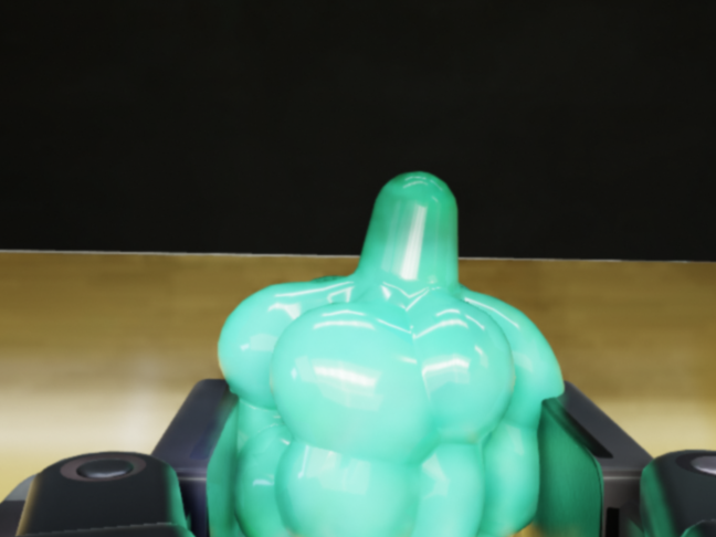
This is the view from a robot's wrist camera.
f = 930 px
(1) Depth estimate for the green bumpy toy located at 343,385, please. [meters]
Solution: That's 0.094 m.
(2) Depth estimate for the surface at 301,160, please. [meters]
Solution: That's 0.200 m.
(3) Depth estimate for the surface at 22,387, please. [meters]
Solution: That's 0.189 m.
